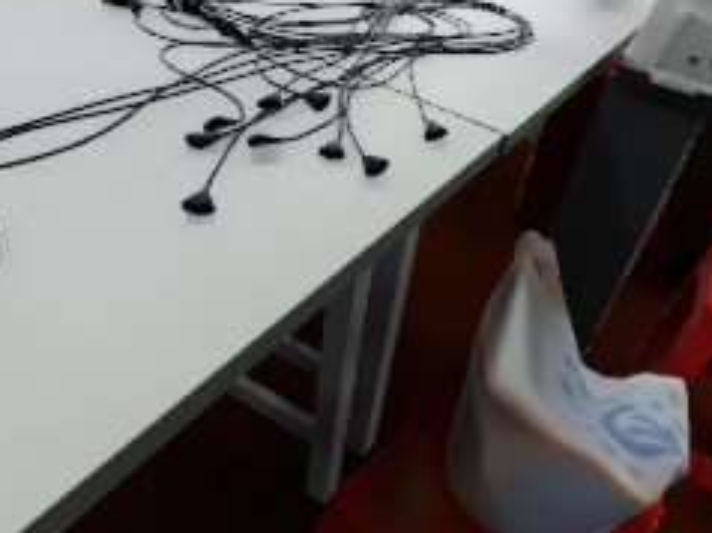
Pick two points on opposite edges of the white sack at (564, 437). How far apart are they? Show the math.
True size ≈ 19.5 cm
Opposite edges: (475, 342), (636, 514)
Apparent size = √((636 - 475)² + (514 - 342)²) = 236 px
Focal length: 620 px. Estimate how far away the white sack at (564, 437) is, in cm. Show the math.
Depth = focal length · true size / apparent size = 620 · 19.5 / 236 = 51.2 cm
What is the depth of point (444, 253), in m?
1.75
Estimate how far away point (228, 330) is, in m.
0.38
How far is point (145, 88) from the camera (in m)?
0.60
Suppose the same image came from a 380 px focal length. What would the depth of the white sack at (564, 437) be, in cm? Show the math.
Depth = focal length · true size / apparent size = 380 · 19.5 / 236 = 31.4 cm
